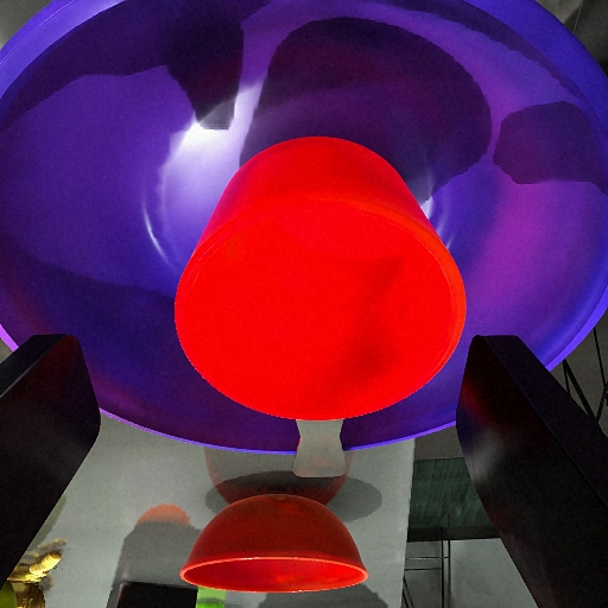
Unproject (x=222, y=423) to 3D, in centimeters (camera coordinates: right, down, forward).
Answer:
(-2.9, 4.3, 14.6)

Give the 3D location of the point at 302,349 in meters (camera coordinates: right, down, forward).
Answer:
(0.000, 0.012, 0.109)

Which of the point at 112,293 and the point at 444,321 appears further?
the point at 112,293

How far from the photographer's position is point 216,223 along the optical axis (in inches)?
2.74

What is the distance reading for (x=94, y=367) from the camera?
12.2 centimetres

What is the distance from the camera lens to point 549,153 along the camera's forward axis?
83 mm

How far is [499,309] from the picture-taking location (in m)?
0.120

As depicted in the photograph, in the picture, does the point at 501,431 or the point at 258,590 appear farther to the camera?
the point at 258,590

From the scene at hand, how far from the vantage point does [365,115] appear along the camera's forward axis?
102mm

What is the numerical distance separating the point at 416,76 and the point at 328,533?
0.278 meters

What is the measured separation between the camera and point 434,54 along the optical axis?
0.268 feet

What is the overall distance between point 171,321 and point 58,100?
8.2cm

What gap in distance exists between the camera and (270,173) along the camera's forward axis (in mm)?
75

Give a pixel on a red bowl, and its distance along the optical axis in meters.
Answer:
(302, 534), 0.266 meters

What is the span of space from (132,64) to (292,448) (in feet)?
0.401

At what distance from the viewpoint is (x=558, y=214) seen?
0.091 metres

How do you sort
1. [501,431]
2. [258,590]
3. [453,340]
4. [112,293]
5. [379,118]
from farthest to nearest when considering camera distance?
[258,590], [112,293], [379,118], [453,340], [501,431]
